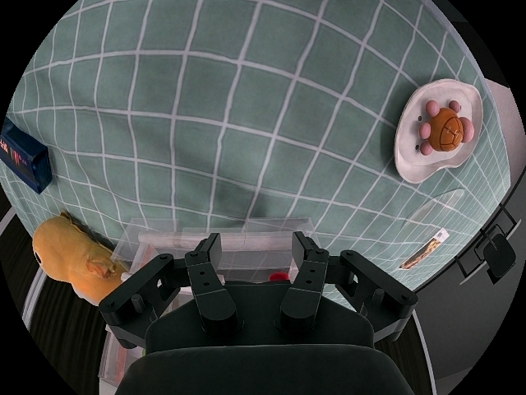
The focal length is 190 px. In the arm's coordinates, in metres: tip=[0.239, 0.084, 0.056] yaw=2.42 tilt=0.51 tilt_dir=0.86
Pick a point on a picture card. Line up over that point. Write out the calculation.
Picture card: at (426, 251)
Going straight down, the gripper lands at: (255, 209)
Error right in the image ~ 0.379 m
Error up in the image ~ -0.152 m
Image right, in the arm's axes = (cos(yaw), sin(yaw)) = (cos(2.42), sin(2.42)) = (-0.751, 0.661)
Image up, in the arm's axes = (-sin(yaw), cos(yaw)) = (-0.661, -0.751)
Move = error right * image right + error up * image up = 0.379 * (-0.751, 0.661) + (-0.152) * (-0.661, -0.751) = (-0.184, 0.365) m
Target = tip + move = (0.239, 0.084) + (-0.184, 0.365) = (0.055, 0.449) m
Distance to move = sqrt((-0.184)**2 + 0.365**2) = 0.409 m
Lined up before moving (within 0.02 m)? 0.409 >= 0.02, so no
